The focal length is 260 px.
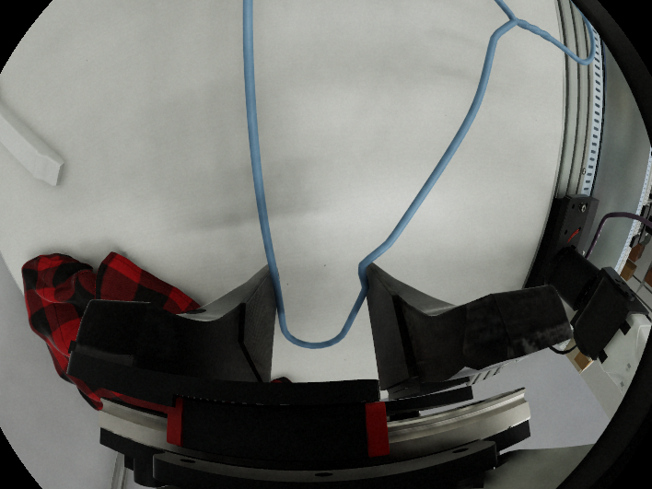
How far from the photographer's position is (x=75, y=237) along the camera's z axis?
0.160 meters

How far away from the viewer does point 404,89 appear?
0.491ft

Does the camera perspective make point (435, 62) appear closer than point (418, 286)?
Yes

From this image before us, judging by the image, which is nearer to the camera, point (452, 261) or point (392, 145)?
point (392, 145)

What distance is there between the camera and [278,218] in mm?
186

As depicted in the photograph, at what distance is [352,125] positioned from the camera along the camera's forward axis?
0.160m

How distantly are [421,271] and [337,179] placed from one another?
4.79 inches

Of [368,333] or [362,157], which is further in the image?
[368,333]

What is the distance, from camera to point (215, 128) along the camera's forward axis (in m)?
0.147

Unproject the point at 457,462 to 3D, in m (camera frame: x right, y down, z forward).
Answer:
(0.017, 0.028, 0.021)

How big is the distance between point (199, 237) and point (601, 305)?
38.7 cm

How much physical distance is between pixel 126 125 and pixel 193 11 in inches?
3.67

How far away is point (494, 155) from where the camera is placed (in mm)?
181

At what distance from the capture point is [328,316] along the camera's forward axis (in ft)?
0.793

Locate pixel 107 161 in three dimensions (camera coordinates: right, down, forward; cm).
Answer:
(-16.9, -6.6, 13.9)

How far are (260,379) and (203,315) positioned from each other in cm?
5.0

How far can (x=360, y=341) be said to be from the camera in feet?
0.882
